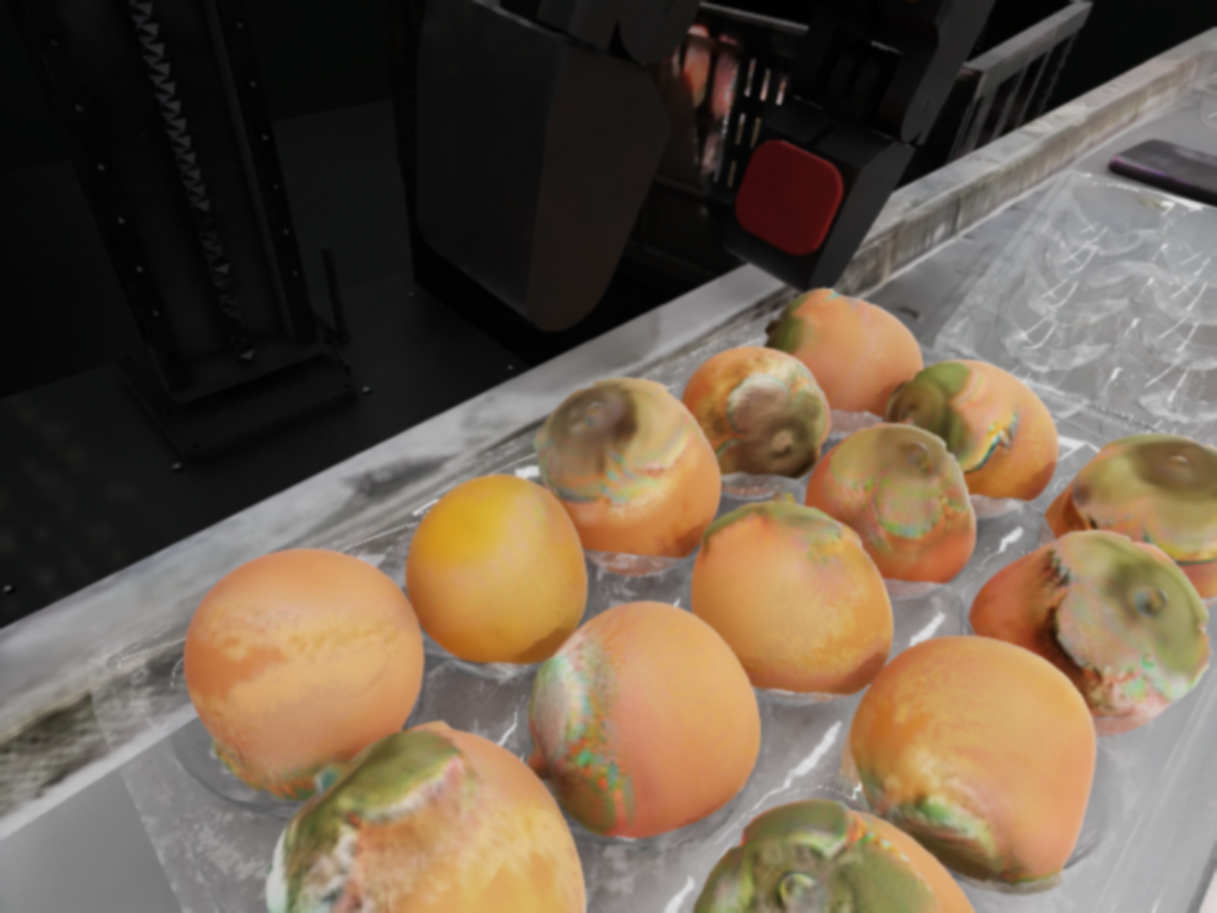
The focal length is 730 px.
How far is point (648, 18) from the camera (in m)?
0.124
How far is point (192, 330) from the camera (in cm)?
67.0
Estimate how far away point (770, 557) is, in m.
0.147
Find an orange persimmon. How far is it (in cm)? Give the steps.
Location: (612, 699)
Edges: (564, 642), (721, 806)
Size in the image = √((721 - 564)² + (806 - 642)²) = 227 px
True size ≈ 3.9 cm
Depth = focal length · true size / size in the image = 730 · 3.9 / 227 = 12.5 cm
